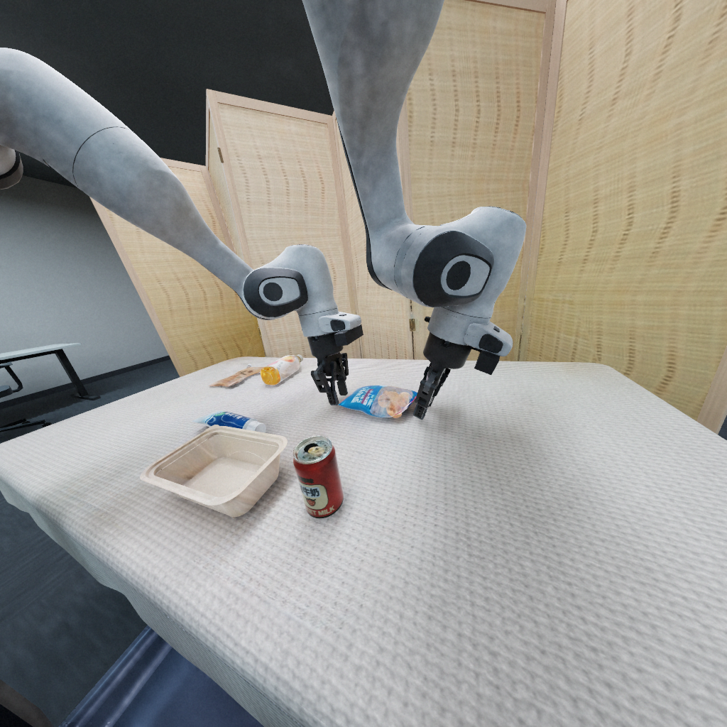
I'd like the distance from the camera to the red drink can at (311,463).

Depth: 255 mm.

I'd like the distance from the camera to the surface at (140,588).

Depth: 243 mm.

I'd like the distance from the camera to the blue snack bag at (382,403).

Depth: 467 mm.

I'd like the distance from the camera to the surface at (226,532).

Depth: 278 mm.

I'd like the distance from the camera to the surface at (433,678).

Depth: 159 mm.

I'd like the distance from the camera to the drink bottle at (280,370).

Depth: 726 mm.

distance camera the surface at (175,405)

Roughly 664 mm from the viewpoint.

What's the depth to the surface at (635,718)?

137 mm from the camera.

